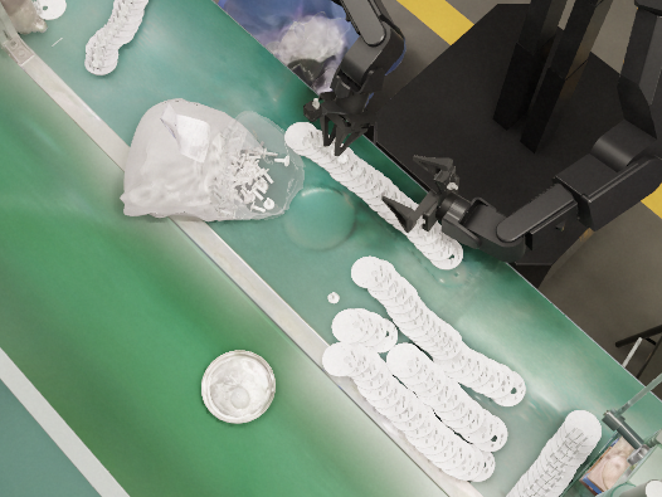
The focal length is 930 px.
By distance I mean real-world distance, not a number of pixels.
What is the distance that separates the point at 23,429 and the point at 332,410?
0.549 m

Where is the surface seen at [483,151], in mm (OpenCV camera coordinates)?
(394, -250, 2411)

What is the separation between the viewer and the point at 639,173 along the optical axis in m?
1.621

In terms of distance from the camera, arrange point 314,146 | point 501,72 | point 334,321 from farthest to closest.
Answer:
point 501,72 > point 314,146 > point 334,321

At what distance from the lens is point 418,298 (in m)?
1.721

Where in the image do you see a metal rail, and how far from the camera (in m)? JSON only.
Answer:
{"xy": [199, 233], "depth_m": 1.782}

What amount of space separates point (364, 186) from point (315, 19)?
3.184 ft

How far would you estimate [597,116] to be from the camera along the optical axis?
2446 mm

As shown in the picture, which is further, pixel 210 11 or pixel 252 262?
pixel 210 11

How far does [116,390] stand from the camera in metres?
1.677

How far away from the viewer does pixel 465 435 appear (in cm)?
162.8

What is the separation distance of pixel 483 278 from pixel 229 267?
477mm

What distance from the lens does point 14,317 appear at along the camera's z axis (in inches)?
68.08

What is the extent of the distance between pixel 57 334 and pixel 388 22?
0.829m

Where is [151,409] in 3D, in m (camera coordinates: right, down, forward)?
(-0.320, 0.288, 1.664)

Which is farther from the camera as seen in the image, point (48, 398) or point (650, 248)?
point (650, 248)

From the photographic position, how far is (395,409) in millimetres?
1631

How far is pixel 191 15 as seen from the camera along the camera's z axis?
6.453 ft

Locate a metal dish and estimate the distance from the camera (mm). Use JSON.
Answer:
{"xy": [242, 388], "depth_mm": 1674}

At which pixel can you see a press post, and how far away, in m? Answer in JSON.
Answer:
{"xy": [656, 493], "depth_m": 1.192}
